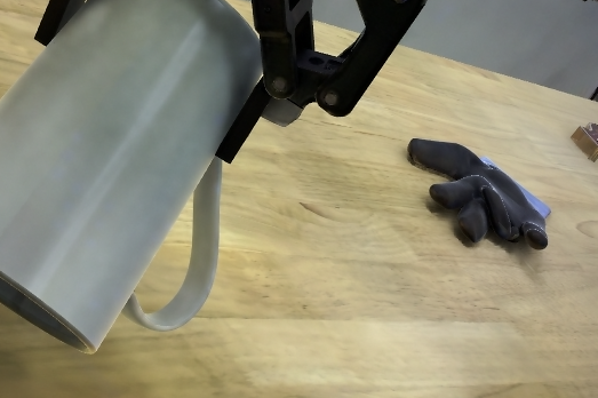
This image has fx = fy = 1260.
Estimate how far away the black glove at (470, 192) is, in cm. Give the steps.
Actual size ≈ 12.9 cm
Endpoints: (409, 143), (541, 249)
Size in pixels = sqrt((541 - 409)^2 + (249 - 143)^2) = 169 px
Distance from the camera = focal length * actual size / size in pixels = 1260 * 12.9 / 169 = 96.2 cm
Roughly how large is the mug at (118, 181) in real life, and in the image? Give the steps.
Actual size ≈ 14.5 cm
Endpoints: (10, 309), (251, 26)
Size in pixels = sqrt((251 - 10)^2 + (309 - 26)^2) = 372 px
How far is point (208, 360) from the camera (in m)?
0.576
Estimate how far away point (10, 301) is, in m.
0.489
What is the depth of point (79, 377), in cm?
51.2
